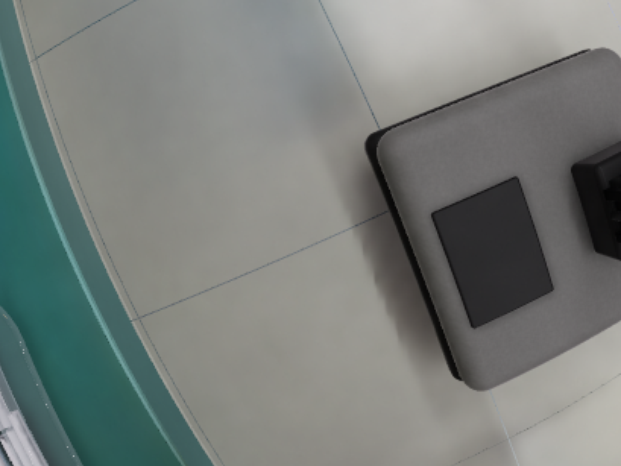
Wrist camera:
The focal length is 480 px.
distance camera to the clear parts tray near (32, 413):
0.168 m
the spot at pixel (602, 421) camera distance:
0.970 m
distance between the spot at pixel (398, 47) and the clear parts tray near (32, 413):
0.865 m
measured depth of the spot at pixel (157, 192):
0.919 m
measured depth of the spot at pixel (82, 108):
0.899 m
